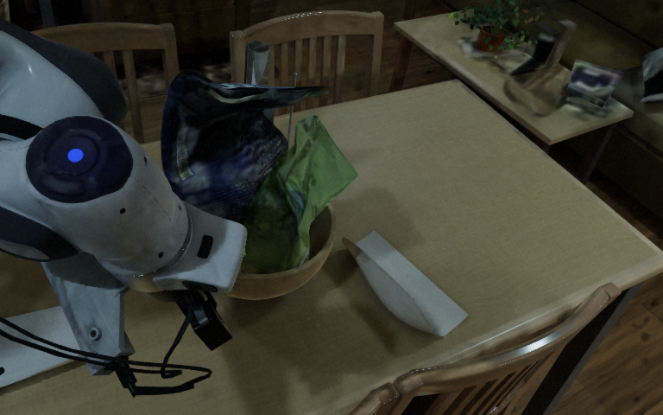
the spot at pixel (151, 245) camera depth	0.498m
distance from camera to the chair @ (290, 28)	1.678m
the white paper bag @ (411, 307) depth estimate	1.050m
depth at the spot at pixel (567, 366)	1.571m
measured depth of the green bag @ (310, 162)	0.944m
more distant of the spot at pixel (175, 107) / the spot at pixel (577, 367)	the spot at pixel (577, 367)
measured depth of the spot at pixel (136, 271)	0.524m
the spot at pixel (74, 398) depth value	0.911m
